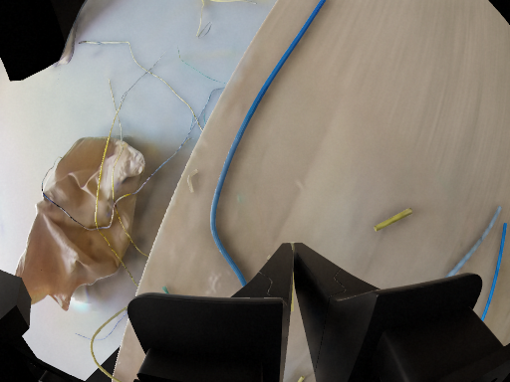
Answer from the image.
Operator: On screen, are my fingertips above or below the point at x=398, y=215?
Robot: The fingertips appear below the point at x=398, y=215 in the photo.
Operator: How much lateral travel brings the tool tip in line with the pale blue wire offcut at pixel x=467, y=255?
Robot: Right: 6 inches.
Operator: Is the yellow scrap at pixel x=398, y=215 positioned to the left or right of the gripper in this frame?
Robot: Right.
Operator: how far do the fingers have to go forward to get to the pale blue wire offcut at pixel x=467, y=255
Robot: About 1 inch.
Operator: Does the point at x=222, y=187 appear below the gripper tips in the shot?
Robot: No.
